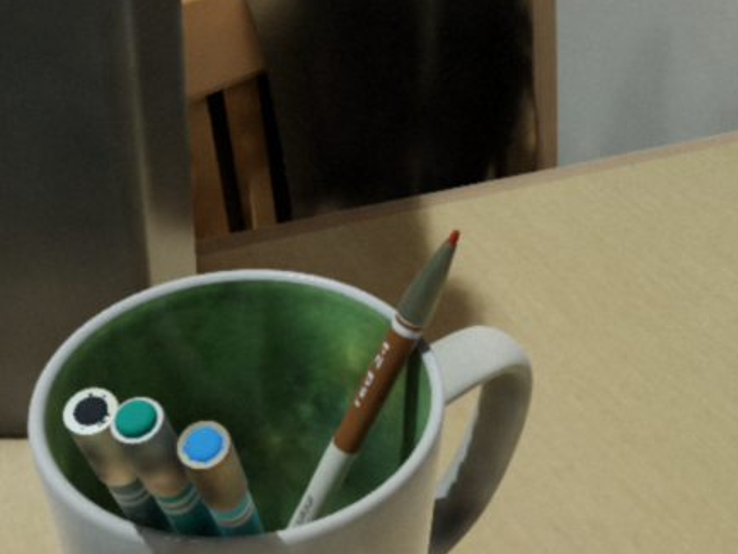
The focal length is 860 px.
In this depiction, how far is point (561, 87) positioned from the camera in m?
1.017

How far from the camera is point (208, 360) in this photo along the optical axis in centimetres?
22.6

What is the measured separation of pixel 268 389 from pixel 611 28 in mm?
797

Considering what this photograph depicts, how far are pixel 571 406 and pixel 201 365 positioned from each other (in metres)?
0.223

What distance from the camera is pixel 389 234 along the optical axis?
51.4 centimetres

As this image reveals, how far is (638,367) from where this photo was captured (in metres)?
0.421

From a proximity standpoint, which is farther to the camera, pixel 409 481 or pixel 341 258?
pixel 341 258

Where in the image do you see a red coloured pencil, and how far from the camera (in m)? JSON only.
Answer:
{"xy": [401, 336], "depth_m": 0.189}

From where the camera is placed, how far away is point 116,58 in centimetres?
27.7

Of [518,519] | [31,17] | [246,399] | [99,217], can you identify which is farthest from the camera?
[518,519]

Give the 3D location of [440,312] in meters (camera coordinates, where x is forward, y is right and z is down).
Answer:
(0.453, 0.038, 0.019)

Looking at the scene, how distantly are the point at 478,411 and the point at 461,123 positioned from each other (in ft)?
1.639

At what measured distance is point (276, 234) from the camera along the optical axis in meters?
0.509

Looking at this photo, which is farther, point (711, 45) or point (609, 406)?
point (711, 45)

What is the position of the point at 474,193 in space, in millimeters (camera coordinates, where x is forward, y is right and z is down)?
(559, 69, -54)

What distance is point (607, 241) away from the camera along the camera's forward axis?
0.518 m

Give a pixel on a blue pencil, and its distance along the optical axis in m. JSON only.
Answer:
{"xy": [215, 449], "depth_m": 0.125}

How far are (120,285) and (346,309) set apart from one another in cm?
14.3

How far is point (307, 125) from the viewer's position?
61.7 centimetres
